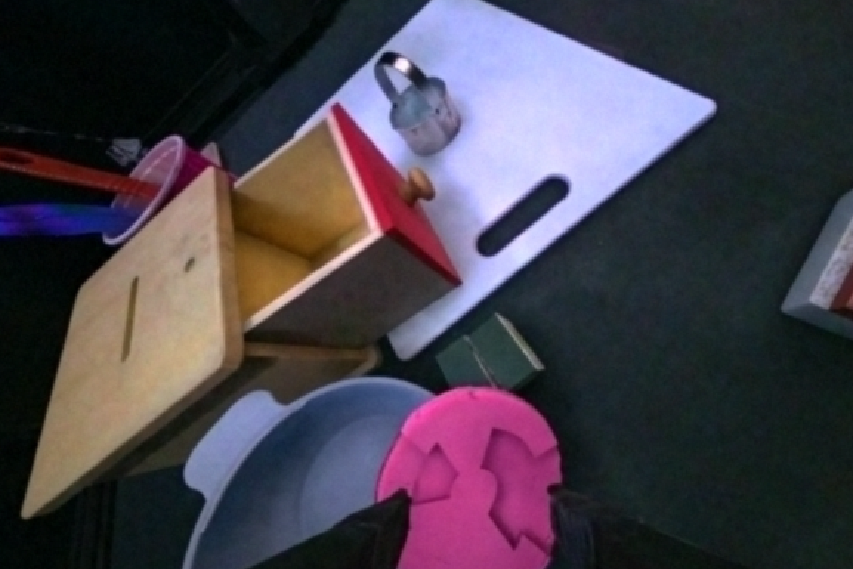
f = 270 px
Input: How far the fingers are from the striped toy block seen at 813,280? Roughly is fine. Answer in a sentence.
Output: That's about 7 inches.
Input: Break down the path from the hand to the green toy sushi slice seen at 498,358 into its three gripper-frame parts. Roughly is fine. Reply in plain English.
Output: 1 inch to the right, 1 inch up and 2 inches forward, relative to the hand.
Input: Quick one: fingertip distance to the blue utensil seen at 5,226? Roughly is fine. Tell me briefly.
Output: About 13 inches straight-line.
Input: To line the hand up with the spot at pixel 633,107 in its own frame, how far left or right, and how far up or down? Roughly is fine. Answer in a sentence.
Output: The sideways and vertical offset from the gripper's axis to the spot at pixel 633,107 is 5 inches right and 8 inches up.
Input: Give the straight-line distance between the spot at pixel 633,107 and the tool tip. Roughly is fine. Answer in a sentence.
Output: I'd put it at 10 inches.
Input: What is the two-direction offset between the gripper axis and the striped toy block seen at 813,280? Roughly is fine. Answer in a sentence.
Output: The in-plane displacement from the gripper axis to the striped toy block seen at 813,280 amounts to 6 inches right and 3 inches up.
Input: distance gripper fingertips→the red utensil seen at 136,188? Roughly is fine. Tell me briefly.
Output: Around 14 inches to the red utensil seen at 136,188.
